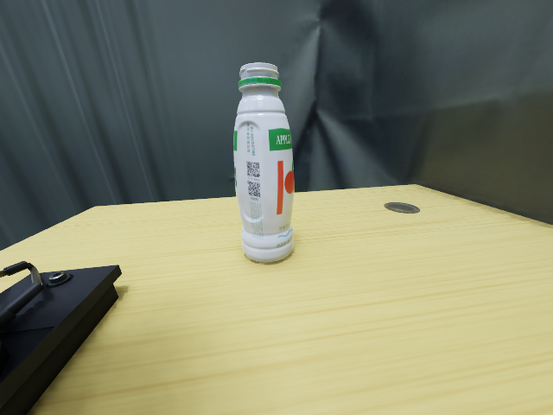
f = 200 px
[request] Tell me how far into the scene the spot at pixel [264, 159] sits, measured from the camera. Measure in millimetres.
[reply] 183 millimetres
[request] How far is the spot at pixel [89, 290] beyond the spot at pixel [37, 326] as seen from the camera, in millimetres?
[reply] 29 millimetres
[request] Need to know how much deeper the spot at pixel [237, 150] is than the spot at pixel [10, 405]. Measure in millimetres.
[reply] 91 millimetres
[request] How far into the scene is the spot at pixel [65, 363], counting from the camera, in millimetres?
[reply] 131 millimetres
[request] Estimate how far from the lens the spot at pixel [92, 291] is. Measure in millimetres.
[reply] 154 millimetres
